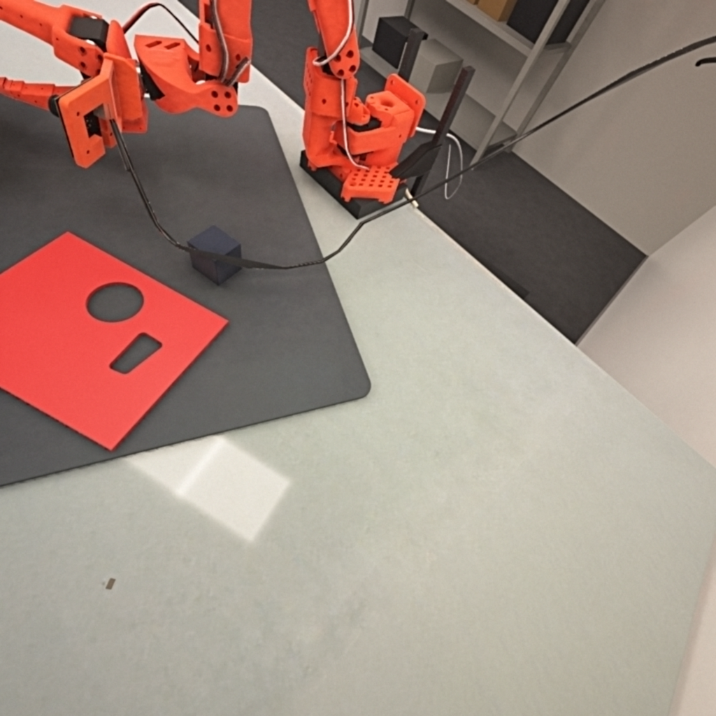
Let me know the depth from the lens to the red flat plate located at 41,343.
The red flat plate located at 41,343 sits about 9.5 inches away.
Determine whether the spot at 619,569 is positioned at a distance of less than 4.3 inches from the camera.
no
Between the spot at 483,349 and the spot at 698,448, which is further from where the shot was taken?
The spot at 698,448 is the more distant one.
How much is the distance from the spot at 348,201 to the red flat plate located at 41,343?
Roughly 11.6 inches.
